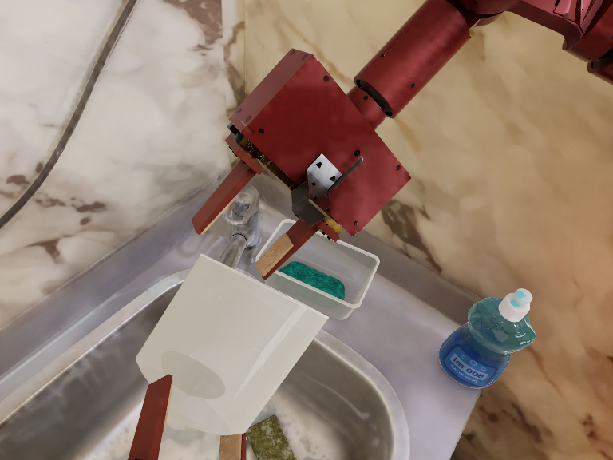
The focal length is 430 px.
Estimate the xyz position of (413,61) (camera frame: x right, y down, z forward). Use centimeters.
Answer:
(8.1, -12.7, 32.7)

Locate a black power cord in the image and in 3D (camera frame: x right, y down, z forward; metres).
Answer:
[31,188], at (-0.291, -0.043, 0.456)

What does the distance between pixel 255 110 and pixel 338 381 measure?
533 mm

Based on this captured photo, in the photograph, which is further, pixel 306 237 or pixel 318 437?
pixel 318 437

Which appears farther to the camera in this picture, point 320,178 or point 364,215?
point 364,215

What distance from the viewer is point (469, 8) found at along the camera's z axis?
325 millimetres

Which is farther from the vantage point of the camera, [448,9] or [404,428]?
[404,428]

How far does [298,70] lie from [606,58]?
0.735ft

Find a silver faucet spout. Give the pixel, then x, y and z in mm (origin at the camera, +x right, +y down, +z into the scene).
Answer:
[242,231], at (-105, 3, 703)

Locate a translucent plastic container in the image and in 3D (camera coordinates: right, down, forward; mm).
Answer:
(239, 337), at (-48, 77, 310)

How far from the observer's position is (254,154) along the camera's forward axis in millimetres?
331

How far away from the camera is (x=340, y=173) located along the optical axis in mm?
345

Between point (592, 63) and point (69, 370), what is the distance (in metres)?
0.707

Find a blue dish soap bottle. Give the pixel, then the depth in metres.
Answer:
[480,360], 0.601 metres

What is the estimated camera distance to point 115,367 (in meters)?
0.701

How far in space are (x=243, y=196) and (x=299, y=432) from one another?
446mm

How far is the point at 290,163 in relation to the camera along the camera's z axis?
1.071 ft

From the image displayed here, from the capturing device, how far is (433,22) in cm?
32.4

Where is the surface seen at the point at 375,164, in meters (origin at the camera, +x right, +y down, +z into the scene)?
(0.057, -0.054, 0.356)

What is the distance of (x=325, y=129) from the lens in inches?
12.79

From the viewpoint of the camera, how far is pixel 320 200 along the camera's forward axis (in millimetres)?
323
